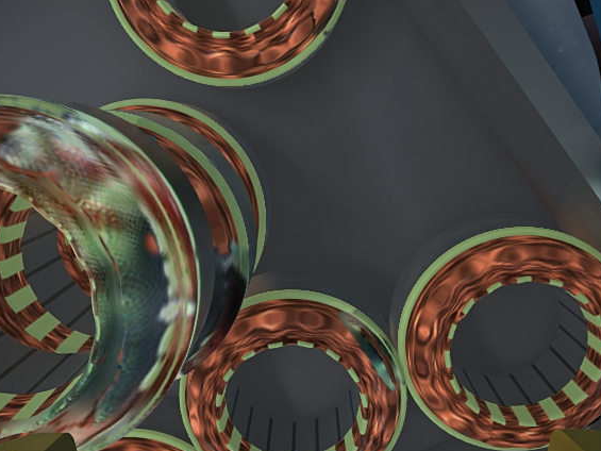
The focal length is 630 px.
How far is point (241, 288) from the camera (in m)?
0.240
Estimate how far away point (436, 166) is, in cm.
33.3
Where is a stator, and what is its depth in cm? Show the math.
Location: (148, 15)
Endpoints: (132, 39), (326, 39)
Span in pixels = 326 - 132 = 194 px
Real span ≈ 8.7 cm
Depth = focal length * real span / span in pixels = 630 * 8.7 / 194 = 28.3 cm
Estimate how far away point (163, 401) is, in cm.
35.5
